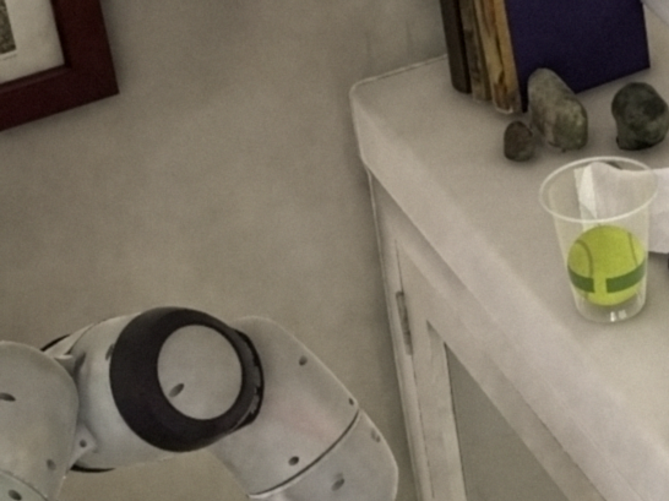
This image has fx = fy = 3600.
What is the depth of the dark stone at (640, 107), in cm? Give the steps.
Real size ≈ 5.7 cm
Opposite edges: (636, 82), (647, 148)
Size in pixels = sqrt((647 - 636)^2 + (148 - 82)^2) = 67 px
Distance from the camera = focal length * real size / size in pixels = 3600 * 5.7 / 67 = 306.3 cm
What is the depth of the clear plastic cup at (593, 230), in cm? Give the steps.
Real size ≈ 12.9 cm
Opposite edges: (583, 315), (602, 156)
Size in pixels = sqrt((602 - 583)^2 + (315 - 156)^2) = 160 px
Distance from the camera = focal length * real size / size in pixels = 3600 * 12.9 / 160 = 290.2 cm
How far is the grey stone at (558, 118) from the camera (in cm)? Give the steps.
Real size ≈ 6.7 cm
Opposite edges: (558, 77), (558, 151)
Size in pixels = 151 - 77 = 74 px
Distance from the camera = focal length * real size / size in pixels = 3600 * 6.7 / 74 = 325.9 cm
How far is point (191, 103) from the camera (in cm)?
319.9
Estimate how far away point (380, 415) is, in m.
3.481
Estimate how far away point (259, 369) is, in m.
2.635
